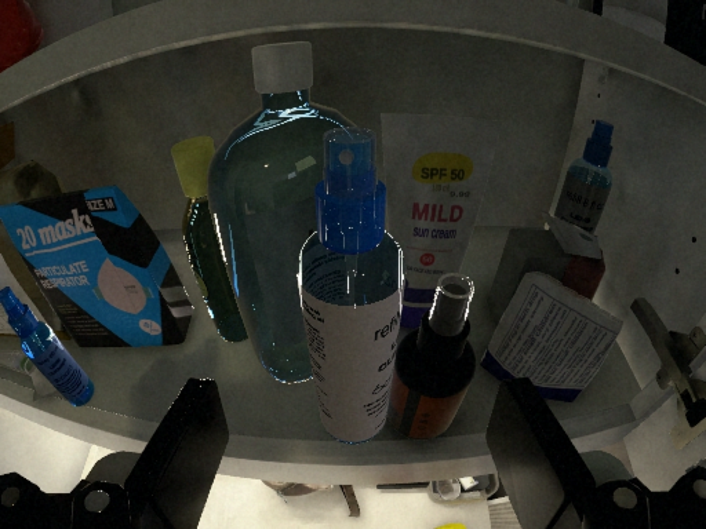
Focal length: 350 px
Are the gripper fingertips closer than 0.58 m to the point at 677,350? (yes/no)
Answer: Yes.
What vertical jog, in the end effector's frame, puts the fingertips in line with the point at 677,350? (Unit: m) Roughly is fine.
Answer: 0.05 down
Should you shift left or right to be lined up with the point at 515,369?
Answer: right
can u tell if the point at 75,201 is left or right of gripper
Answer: left
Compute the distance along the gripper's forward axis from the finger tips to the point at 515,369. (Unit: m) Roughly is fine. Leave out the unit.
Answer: 0.13
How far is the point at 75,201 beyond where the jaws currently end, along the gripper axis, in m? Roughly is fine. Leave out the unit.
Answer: 0.11
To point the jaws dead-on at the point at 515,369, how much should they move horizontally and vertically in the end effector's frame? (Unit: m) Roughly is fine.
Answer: 0.12 right; 0.09 down
